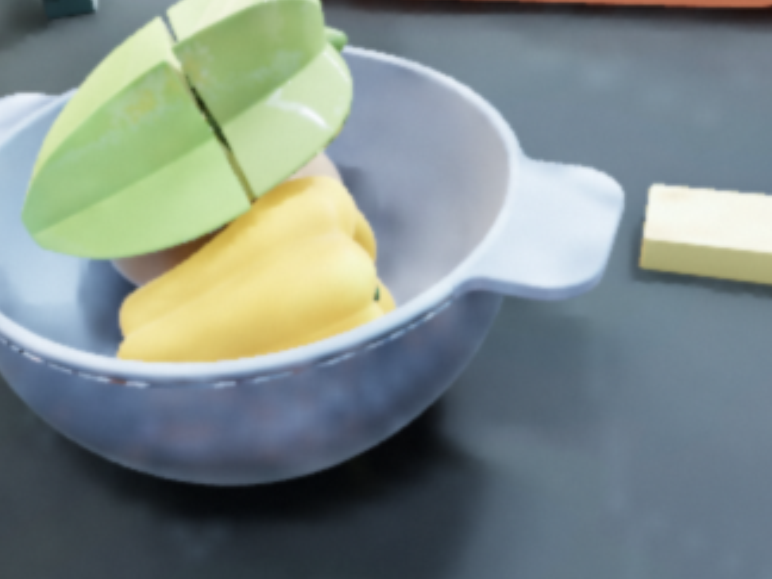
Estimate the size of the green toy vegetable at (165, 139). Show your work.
Physical size ≈ 7.4 cm
Edges: (31, 236), (325, 26)
Apparent size = √((325 - 31)² + (236 - 26)²) = 361 px
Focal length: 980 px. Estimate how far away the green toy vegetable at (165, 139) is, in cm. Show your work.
Distance = focal length · physical size / apparent size = 980 · 7.4 / 361 = 20.1 cm
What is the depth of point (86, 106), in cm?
20.4
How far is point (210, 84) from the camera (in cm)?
18.6
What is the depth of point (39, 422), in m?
0.23
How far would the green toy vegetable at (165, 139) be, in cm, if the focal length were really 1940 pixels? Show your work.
Distance = focal length · physical size / apparent size = 1940 · 7.4 / 361 = 39.8 cm
